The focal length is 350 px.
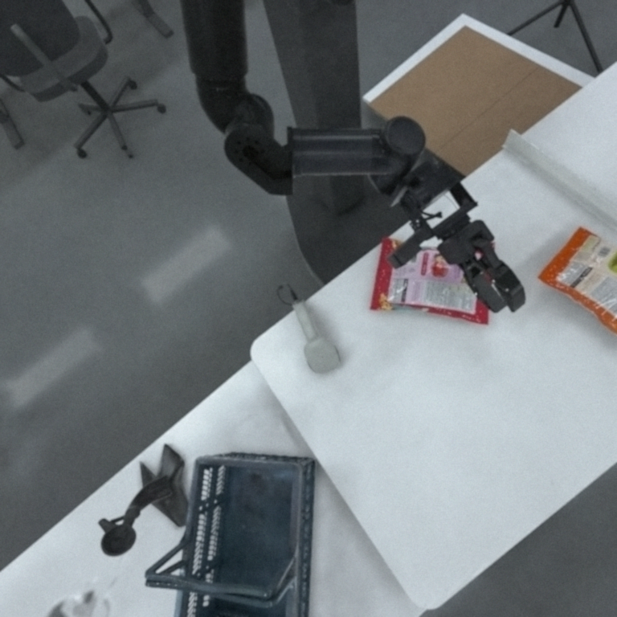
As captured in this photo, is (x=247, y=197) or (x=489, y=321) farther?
(x=247, y=197)

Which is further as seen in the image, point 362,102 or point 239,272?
point 362,102

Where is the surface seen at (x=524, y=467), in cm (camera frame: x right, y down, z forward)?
(39.3, 28.9, 63.7)

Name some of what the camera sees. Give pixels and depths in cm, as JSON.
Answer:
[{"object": "black scanner stand", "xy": [164, 498], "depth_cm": 76.2}, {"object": "white divider strip", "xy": [529, 157], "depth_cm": 80.9}, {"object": "grey blue plastic crate", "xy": [257, 557], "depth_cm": 71.2}, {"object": "grey handheld barcode scanner", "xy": [325, 356], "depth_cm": 71.8}]

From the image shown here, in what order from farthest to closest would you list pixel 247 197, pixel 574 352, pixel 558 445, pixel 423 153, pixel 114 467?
pixel 247 197
pixel 423 153
pixel 114 467
pixel 574 352
pixel 558 445

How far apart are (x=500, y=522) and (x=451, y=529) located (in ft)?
0.280

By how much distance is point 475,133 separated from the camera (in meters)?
1.623

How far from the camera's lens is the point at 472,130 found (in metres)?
1.631

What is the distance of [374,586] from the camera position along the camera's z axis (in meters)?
0.662

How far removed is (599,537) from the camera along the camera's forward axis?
1.165m

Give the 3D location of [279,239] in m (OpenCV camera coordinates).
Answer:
(-0.145, -0.353, 1.775)

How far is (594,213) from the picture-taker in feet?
2.459

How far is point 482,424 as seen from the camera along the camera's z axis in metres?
0.671

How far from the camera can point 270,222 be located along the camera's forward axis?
181.7cm

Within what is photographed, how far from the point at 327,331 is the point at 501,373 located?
0.362 meters

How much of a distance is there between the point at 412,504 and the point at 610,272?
0.563 m

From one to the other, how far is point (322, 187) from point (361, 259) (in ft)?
1.936

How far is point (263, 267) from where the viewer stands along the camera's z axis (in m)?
1.745
